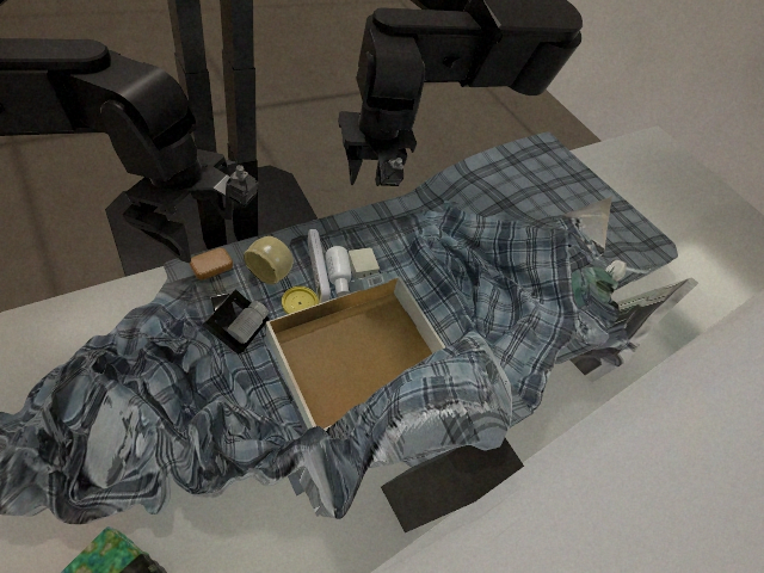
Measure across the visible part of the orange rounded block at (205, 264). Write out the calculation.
True size ≈ 6.2 cm
Edges: (192, 270), (229, 256)
Size in pixels = √((229 − 192)² + (270 − 256)²) = 40 px
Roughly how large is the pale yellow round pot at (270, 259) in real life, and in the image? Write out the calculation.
True size ≈ 7.2 cm
Edges: (253, 243), (285, 275)
Size in pixels = √((285 − 253)² + (275 − 243)²) = 45 px
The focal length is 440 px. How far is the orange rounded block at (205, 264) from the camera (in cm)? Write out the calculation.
Distance from the camera = focal length × true size ÷ size in pixels = 440 × 6.2 ÷ 40 = 68.2 cm
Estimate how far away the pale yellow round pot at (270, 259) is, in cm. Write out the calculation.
Distance from the camera = focal length × true size ÷ size in pixels = 440 × 7.2 ÷ 45 = 70.4 cm
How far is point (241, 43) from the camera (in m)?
0.858
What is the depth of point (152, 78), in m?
0.431
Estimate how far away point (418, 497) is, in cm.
52.8
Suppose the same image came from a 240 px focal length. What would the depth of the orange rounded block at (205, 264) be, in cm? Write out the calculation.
Distance from the camera = focal length × true size ÷ size in pixels = 240 × 6.2 ÷ 40 = 37.2 cm
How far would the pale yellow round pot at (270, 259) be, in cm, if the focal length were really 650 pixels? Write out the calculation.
Distance from the camera = focal length × true size ÷ size in pixels = 650 × 7.2 ÷ 45 = 104.0 cm
